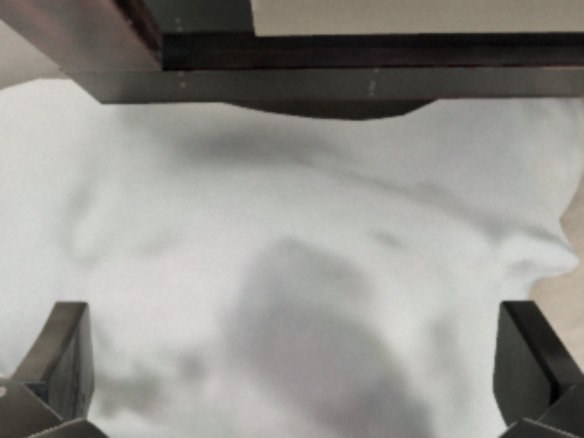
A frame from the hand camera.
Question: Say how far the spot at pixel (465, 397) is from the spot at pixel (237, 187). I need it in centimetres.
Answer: Approx. 7.3 centimetres.

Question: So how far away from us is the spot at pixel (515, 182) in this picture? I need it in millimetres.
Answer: Approx. 230 millimetres.

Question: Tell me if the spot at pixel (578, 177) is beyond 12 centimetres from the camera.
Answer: Yes.

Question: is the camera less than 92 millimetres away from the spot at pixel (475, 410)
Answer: No.

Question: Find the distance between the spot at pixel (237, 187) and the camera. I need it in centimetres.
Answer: Approx. 21.4 centimetres.

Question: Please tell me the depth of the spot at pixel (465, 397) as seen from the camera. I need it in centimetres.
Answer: Approx. 19.9 centimetres.

